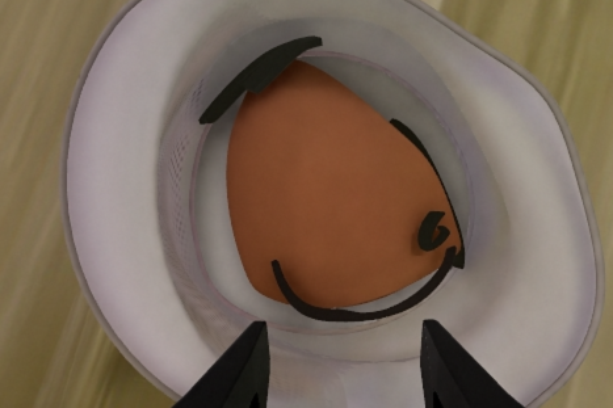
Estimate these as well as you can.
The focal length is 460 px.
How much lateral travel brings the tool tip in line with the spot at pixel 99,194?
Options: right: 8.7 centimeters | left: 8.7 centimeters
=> left: 8.7 centimeters
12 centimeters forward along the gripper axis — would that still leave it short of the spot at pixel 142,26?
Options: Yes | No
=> No
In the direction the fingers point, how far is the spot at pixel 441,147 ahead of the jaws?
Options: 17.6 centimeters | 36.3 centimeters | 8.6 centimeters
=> 17.6 centimeters
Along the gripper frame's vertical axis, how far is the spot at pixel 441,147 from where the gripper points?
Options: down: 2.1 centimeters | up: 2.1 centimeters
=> down: 2.1 centimeters
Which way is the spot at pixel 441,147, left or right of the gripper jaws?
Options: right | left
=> right
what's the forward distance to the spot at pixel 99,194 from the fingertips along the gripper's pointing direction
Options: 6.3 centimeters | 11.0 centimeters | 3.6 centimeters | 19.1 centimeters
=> 6.3 centimeters
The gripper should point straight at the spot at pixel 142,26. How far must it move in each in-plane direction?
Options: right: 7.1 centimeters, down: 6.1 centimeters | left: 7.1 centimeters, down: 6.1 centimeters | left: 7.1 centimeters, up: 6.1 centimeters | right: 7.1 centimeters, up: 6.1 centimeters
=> left: 7.1 centimeters, up: 6.1 centimeters
